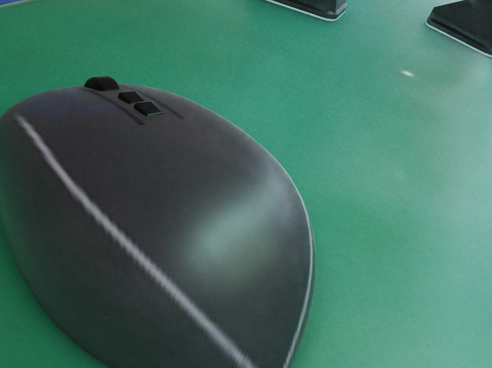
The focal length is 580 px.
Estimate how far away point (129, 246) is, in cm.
12.7
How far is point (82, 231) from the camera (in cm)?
13.1
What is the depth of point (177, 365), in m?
0.129
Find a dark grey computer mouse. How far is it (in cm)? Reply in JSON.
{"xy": [181, 266], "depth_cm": 12.6}
